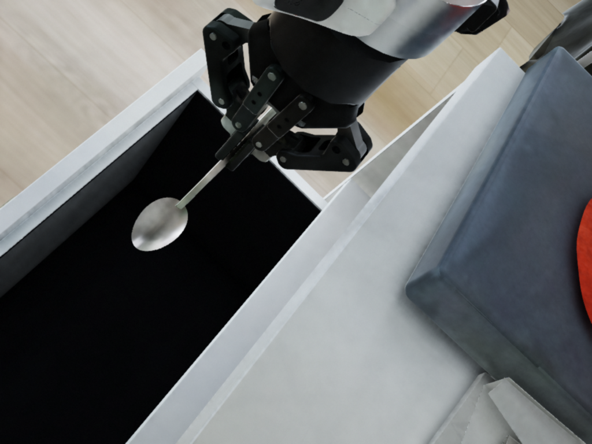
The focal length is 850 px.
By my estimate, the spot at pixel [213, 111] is 82.7 centimetres from the camera.
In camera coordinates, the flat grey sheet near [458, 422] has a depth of 49.0 centimetres.
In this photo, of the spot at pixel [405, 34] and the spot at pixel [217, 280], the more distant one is the spot at pixel [217, 280].
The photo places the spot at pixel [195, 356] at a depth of 92.4 centimetres.
